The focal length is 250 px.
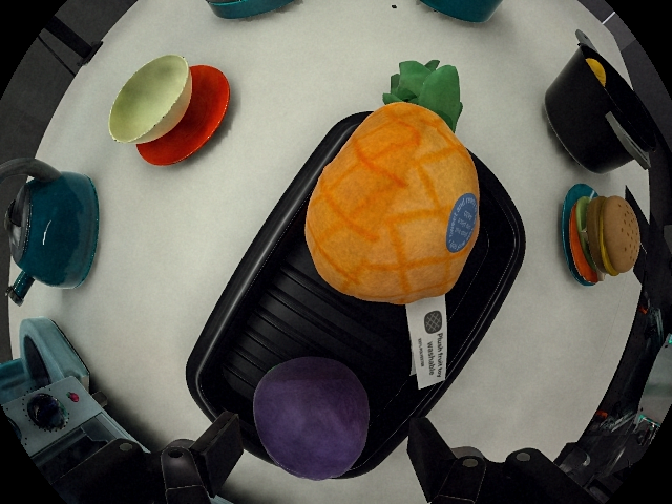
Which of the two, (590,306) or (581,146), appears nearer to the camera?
(581,146)

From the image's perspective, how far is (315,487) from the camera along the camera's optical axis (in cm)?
16.2

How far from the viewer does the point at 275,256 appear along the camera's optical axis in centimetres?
14.5

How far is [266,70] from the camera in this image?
0.560 ft

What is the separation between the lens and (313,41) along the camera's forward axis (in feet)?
0.562

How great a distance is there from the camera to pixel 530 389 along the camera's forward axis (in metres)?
0.164

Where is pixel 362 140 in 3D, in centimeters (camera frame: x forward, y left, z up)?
(9.2, -1.0, 4.4)

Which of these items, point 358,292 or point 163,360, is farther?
point 163,360

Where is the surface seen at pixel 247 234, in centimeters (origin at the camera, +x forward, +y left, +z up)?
(16.8, 6.1, 1.2)

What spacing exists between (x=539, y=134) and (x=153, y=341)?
0.394 meters

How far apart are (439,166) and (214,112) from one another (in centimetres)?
17.4

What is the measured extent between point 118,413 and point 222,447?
0.771 ft

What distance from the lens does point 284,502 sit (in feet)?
0.531

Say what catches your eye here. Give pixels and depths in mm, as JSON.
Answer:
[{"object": "black pot", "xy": [594, 132], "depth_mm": 113}, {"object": "toy hamburger", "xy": [593, 228], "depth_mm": 125}, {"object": "pale green bowl", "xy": [159, 83], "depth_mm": 149}, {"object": "purple plush toy", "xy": [290, 411], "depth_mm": 89}, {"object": "orange pineapple", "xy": [379, 210], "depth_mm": 82}, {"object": "teal kettle", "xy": [67, 211], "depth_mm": 130}]

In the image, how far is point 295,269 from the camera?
16.5 centimetres

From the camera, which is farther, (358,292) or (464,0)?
(464,0)

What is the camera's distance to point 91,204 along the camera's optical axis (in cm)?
15.7

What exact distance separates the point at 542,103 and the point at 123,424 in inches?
22.44
